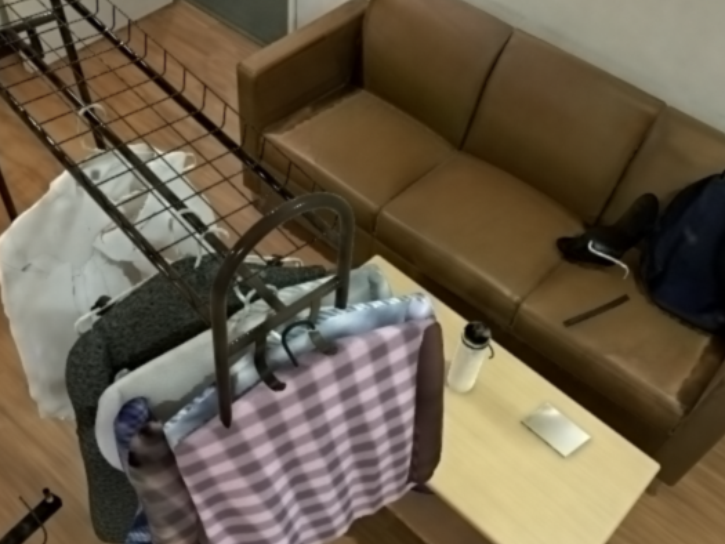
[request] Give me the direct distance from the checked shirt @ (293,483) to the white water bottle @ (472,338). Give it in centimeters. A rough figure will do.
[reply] 75
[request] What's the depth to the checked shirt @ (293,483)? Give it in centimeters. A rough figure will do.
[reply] 134
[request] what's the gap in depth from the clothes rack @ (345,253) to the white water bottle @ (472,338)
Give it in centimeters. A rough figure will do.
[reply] 92
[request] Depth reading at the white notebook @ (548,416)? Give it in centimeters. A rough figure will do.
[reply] 206
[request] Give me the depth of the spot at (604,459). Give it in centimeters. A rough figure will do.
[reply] 200
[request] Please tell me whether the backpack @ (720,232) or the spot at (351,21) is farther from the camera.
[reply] spot at (351,21)
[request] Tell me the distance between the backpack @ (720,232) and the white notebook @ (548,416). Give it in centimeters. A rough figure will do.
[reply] 75
